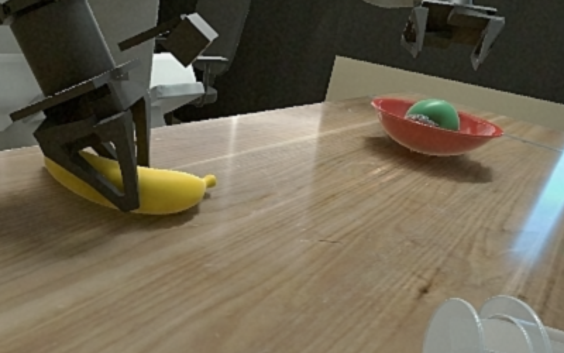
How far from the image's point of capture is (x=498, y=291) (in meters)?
0.365

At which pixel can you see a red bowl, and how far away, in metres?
[413,140], 0.613 metres

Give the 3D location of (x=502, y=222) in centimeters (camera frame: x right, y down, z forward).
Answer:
(21.1, 4.5, 49.6)

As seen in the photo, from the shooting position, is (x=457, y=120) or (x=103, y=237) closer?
(x=103, y=237)

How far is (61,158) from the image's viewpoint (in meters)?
0.277

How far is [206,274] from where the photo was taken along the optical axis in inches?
11.29

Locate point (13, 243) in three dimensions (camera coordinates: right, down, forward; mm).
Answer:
(-180, 45, 259)

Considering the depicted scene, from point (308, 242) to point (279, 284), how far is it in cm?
6.8

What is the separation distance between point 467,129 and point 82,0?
0.577m

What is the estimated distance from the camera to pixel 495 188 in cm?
59.5

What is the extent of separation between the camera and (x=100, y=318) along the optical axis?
0.225 meters

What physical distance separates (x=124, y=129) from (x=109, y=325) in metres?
0.122

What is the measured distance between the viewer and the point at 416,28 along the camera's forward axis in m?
0.714

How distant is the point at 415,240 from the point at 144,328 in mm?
260

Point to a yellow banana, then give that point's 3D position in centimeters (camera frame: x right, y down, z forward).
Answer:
(160, 185), at (-9.5, 0.7, 31.8)

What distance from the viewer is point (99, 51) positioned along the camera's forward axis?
27.8 centimetres

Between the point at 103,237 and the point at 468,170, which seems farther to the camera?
the point at 468,170

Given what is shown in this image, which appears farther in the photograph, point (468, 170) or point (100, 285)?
point (468, 170)

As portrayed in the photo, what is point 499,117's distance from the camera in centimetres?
106.8
